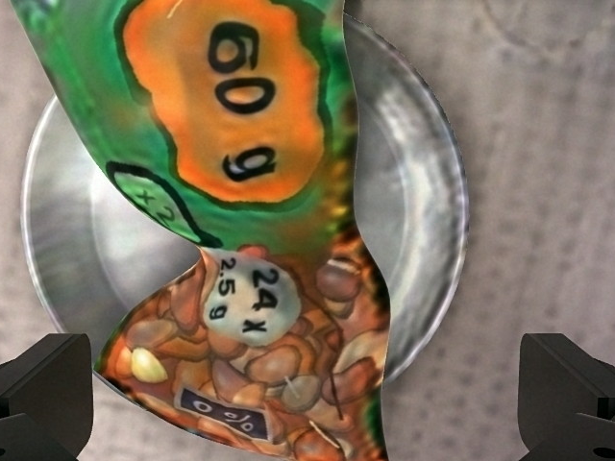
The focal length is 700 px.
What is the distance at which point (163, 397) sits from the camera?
0.699 feet

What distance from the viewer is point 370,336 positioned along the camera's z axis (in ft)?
0.678

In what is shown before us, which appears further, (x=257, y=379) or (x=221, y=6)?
(x=257, y=379)

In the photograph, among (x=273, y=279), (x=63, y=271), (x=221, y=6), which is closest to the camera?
(x=221, y=6)

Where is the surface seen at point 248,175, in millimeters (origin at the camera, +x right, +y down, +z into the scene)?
(-16, -15, 189)

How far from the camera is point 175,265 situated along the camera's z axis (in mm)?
240

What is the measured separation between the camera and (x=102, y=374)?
219mm

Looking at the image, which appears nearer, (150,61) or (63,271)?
(150,61)

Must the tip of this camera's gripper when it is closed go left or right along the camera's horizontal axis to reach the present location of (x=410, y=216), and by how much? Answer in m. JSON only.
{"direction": "right", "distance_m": 0.036}

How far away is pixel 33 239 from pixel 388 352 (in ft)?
0.399

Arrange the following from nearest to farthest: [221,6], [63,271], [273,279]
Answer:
[221,6], [273,279], [63,271]

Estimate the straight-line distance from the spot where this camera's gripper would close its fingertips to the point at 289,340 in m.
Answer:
0.056

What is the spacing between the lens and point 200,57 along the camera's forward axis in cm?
18.1

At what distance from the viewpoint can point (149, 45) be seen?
181 mm

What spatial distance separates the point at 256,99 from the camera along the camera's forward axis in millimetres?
184

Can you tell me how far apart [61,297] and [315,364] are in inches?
3.49

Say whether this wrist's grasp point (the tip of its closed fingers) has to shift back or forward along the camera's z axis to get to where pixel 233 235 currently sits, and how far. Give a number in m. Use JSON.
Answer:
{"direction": "forward", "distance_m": 0.056}

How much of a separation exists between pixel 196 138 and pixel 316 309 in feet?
0.196

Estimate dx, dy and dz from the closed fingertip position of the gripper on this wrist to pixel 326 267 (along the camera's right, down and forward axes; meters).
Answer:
(0.006, -0.018, 0.060)

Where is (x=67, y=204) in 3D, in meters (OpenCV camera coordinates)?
(-0.080, -0.009, 0.233)

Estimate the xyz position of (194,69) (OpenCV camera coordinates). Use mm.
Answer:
(-29, -42, 182)

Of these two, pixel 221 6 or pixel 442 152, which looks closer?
pixel 221 6

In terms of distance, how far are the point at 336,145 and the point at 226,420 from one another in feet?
0.296

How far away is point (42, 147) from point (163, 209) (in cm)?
5.1

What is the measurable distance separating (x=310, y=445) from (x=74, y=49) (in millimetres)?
135

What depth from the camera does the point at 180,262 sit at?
0.788 ft

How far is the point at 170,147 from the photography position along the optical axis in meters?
0.188
